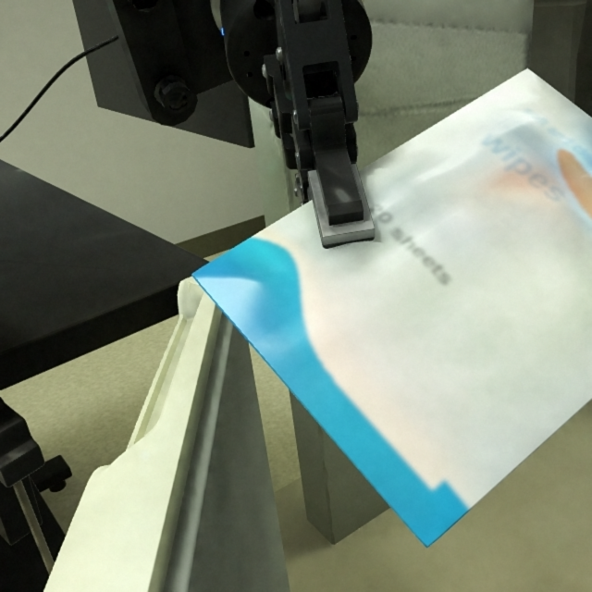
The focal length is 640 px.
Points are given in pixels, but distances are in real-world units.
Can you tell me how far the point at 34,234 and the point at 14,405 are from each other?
1.438 metres

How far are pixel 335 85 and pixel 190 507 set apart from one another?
0.634 feet

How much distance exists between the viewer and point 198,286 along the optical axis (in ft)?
1.471

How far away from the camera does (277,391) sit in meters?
1.790

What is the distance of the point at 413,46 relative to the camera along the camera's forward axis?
3.307 feet

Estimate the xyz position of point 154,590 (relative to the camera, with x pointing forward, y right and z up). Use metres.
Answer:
(0.231, -0.051, -0.106)

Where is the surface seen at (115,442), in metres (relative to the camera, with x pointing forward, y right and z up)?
(1.665, -0.467, -0.379)

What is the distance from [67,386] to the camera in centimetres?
193.2

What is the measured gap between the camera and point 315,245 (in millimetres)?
256

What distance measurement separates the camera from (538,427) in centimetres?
22.5

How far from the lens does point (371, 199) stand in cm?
26.7

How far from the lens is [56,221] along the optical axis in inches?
24.86

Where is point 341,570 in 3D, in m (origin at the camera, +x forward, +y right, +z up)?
(1.239, 0.088, -0.527)

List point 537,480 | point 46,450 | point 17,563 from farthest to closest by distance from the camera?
point 46,450 > point 537,480 > point 17,563

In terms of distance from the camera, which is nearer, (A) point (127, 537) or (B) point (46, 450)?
(A) point (127, 537)

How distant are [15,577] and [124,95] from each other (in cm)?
94.2

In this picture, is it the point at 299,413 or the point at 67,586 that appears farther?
the point at 299,413

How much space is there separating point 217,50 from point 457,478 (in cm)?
29.4

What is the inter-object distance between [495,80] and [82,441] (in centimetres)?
130.5

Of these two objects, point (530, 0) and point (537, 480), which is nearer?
point (530, 0)

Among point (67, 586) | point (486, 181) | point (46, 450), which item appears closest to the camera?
point (67, 586)

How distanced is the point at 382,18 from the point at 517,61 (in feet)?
1.095

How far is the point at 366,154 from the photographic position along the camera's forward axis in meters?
1.023
